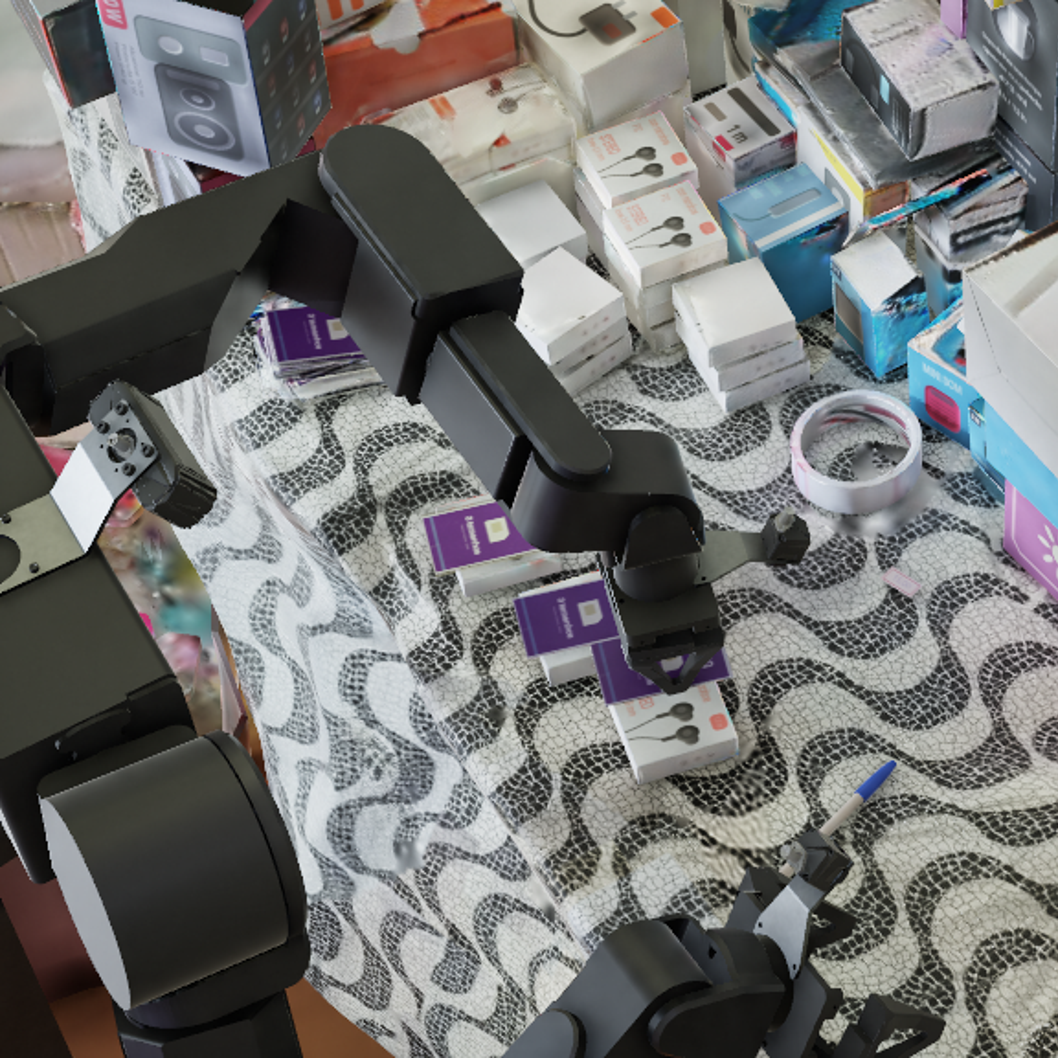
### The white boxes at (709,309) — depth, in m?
2.27 m.

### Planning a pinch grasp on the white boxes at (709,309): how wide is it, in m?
0.08 m wide.

